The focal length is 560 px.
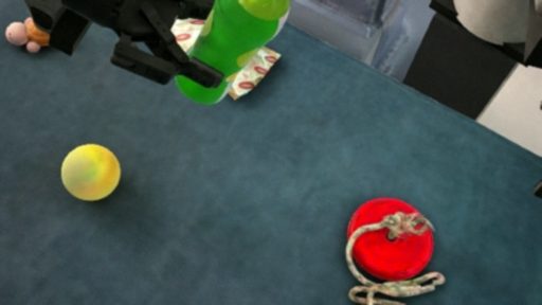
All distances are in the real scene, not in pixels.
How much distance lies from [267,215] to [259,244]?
37 millimetres

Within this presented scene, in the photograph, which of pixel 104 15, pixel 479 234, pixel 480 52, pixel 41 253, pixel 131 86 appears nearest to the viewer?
pixel 104 15

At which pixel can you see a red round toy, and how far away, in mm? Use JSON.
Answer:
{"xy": [413, 230], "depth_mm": 645}

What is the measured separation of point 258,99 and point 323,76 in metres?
0.098

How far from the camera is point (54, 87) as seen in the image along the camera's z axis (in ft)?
2.394

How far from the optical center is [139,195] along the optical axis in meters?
0.663

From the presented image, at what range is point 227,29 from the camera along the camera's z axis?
0.500 meters

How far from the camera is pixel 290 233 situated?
655mm

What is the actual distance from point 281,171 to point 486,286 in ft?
0.896

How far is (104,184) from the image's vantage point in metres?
0.619

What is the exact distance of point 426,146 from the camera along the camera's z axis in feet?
2.395

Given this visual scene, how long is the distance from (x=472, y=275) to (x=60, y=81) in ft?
1.861

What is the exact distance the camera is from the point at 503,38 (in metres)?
0.809

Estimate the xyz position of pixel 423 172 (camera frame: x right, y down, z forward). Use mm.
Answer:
(194, 25, 711)

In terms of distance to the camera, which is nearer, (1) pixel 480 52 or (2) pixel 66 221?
(2) pixel 66 221

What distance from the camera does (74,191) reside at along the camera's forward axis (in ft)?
2.023

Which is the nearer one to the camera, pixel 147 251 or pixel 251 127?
pixel 147 251

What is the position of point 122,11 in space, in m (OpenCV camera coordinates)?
(-0.141, -0.134, 0.533)

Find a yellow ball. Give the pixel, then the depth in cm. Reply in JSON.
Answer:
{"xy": [83, 177], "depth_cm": 60.7}
